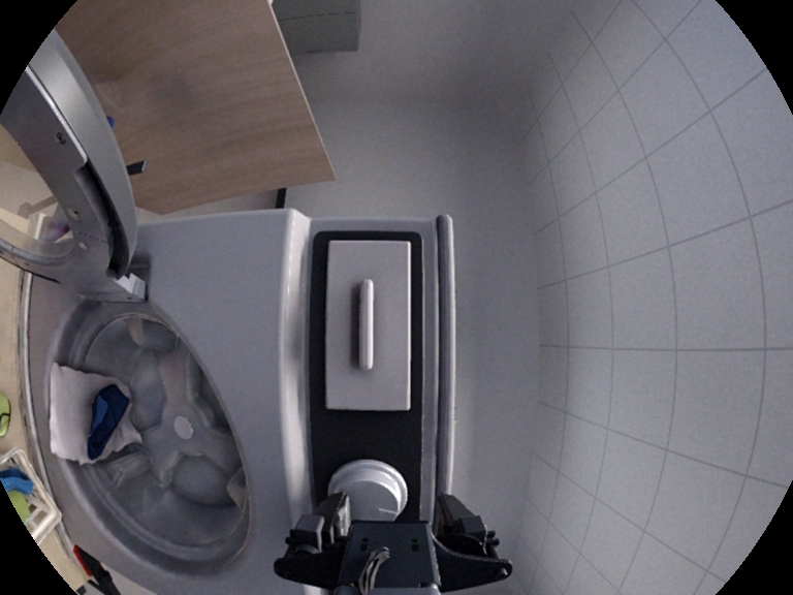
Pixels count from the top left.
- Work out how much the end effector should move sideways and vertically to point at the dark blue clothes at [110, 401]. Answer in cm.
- Roughly 32.7 cm to the left and 1.0 cm up.
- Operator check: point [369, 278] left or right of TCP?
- Looks like left.
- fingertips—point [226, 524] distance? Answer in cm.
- Approximately 19.9 cm.
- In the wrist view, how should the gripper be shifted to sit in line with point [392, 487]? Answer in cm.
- The offset is 0.0 cm to the right and 1.1 cm up.
